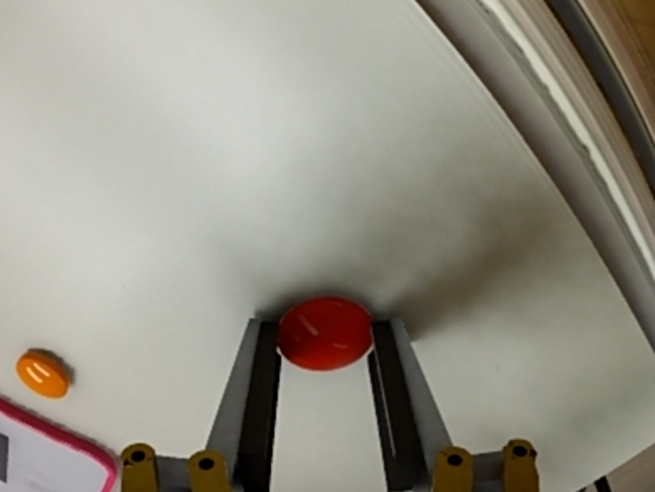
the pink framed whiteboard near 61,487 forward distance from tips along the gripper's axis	21 millimetres
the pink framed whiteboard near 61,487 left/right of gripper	left
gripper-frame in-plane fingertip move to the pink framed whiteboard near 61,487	left by 185 millimetres, down by 164 millimetres
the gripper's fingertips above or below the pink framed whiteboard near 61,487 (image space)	above
